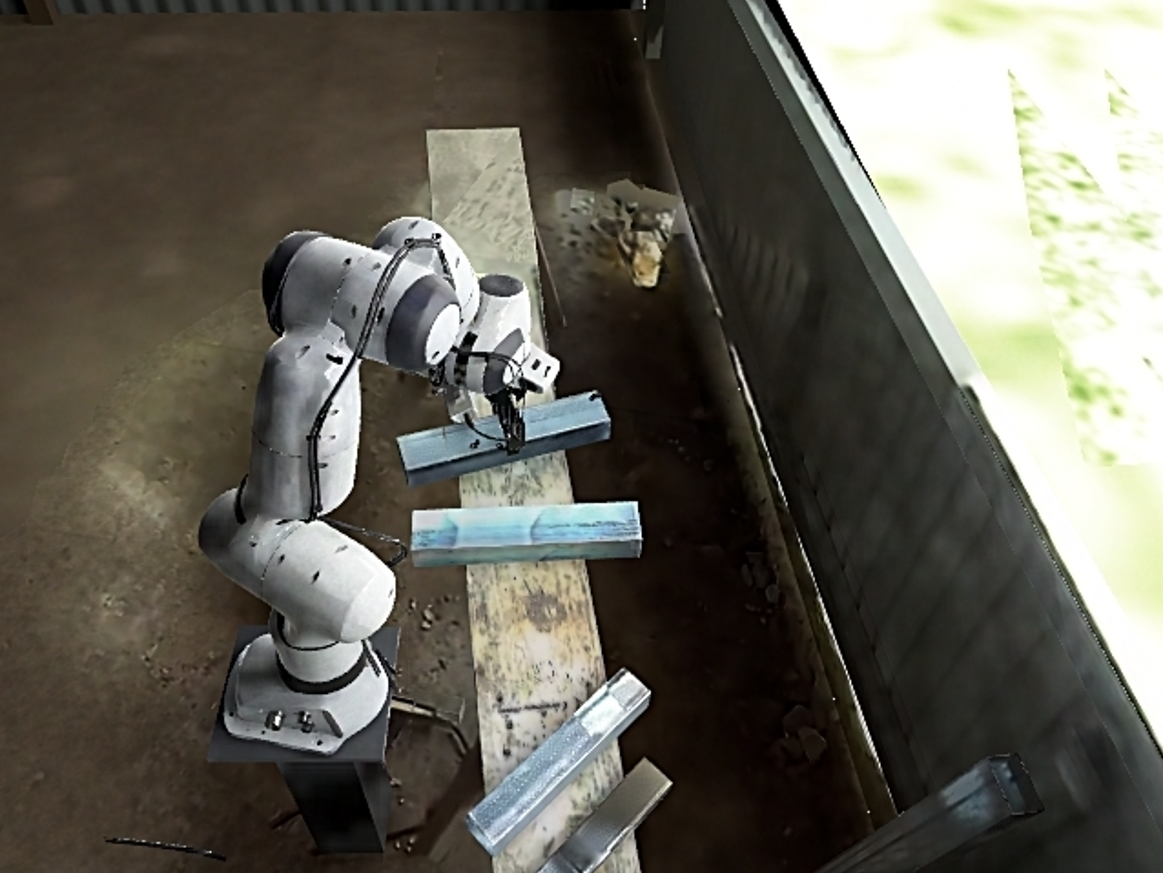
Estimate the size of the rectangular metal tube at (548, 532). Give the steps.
Real span ≈ 35.6 cm
Opposite edges: (412, 538), (639, 528)
Span in the image = sqrt((639 - 412)^2 + (538 - 528)^2) = 227 px
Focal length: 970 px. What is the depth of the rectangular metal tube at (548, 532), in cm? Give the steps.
Distance from the camera = focal length * real span / span in the image = 970 * 35.6 / 227 = 152.1 cm
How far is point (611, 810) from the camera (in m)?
1.266
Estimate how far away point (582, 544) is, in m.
1.516
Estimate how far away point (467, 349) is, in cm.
137.1
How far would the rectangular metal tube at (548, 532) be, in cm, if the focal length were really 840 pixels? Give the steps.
Distance from the camera = focal length * real span / span in the image = 840 * 35.6 / 227 = 131.7 cm
